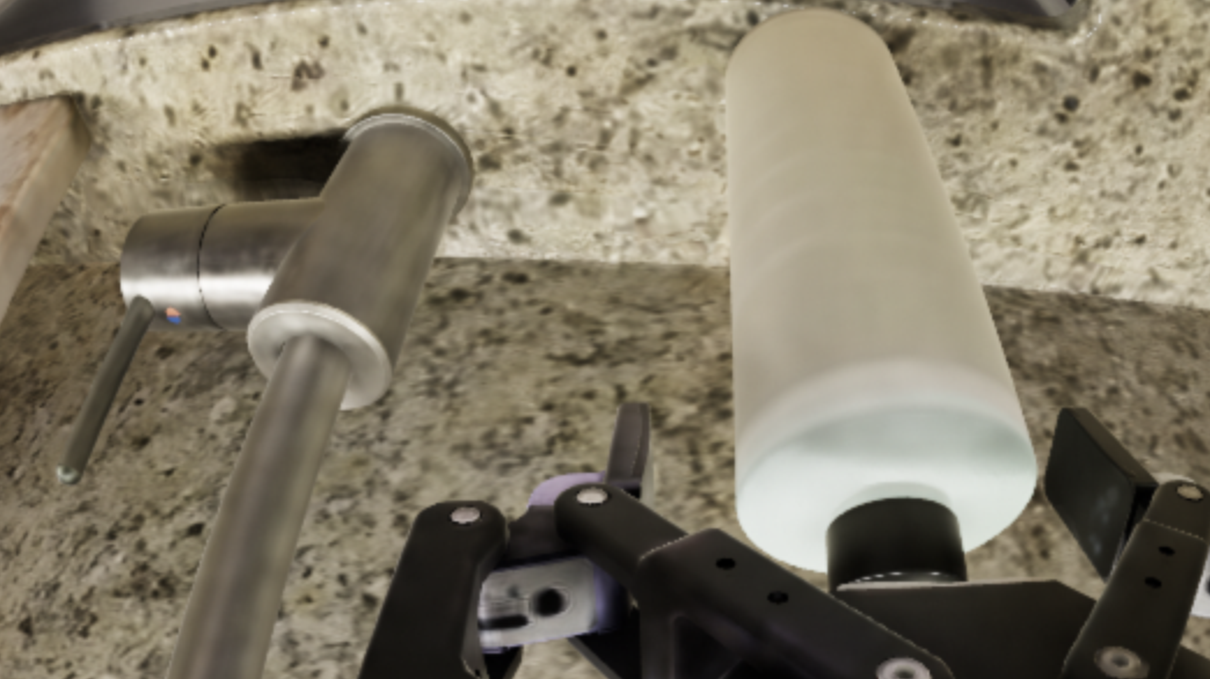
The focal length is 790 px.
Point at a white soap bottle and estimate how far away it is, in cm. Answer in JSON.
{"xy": [868, 302], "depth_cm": 14.8}
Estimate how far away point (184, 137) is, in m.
0.27
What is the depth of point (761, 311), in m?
0.16
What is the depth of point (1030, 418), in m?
0.29
